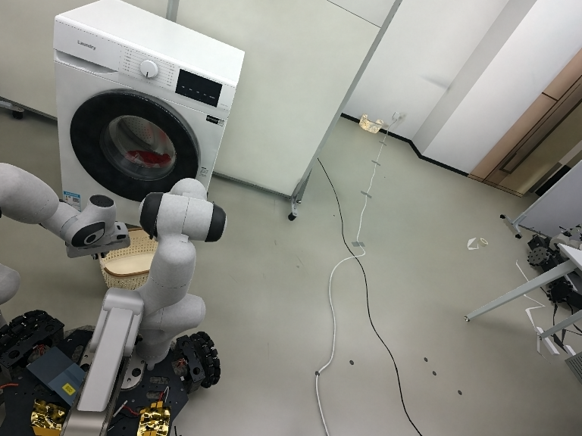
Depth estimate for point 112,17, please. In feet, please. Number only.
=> 4
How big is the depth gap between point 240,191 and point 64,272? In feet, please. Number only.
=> 3
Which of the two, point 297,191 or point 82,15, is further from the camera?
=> point 297,191
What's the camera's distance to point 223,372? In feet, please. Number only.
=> 4
